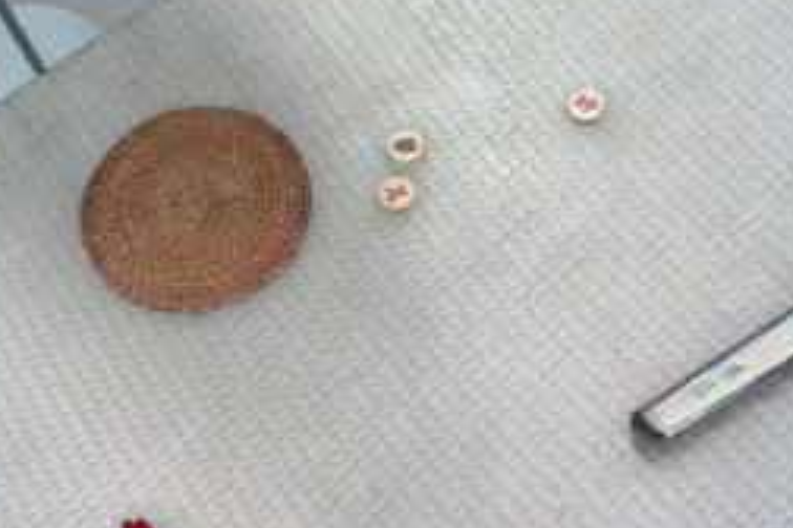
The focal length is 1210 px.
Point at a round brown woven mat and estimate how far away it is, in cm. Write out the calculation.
Position in the image: (174, 209)
Edge pixels: (79, 210), (311, 210)
Size in the image = 311 − 79 = 232 px
Actual size ≈ 15.9 cm
Distance = focal length × actual size / size in the image = 1210 × 15.9 / 232 = 82.9 cm
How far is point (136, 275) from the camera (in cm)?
79.6
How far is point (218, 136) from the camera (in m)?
0.839
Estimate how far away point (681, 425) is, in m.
0.707
